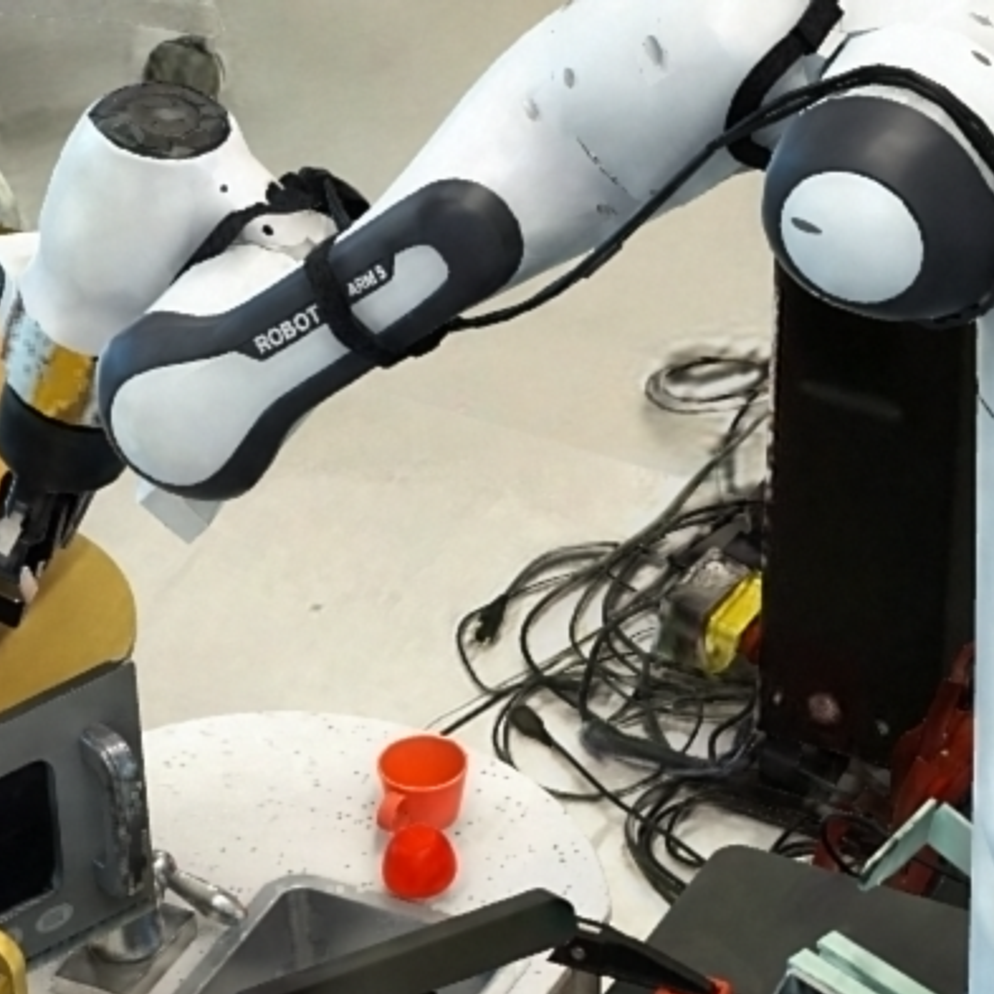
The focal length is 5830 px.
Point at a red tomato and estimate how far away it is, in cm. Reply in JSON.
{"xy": [416, 868], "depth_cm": 362.4}
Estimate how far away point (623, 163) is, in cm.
272.7
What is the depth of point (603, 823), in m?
4.621
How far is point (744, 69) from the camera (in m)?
2.677
